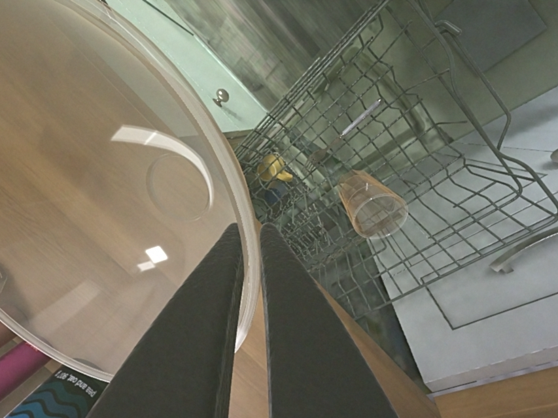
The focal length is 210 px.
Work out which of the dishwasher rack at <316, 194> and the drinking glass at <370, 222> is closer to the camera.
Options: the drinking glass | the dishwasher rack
the drinking glass

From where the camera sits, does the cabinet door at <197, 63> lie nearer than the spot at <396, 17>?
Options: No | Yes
No

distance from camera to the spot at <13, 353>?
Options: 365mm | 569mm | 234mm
365mm

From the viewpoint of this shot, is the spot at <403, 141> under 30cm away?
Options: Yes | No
No

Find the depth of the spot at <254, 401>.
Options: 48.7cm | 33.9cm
33.9cm

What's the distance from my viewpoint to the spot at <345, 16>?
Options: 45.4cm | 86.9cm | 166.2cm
86.9cm

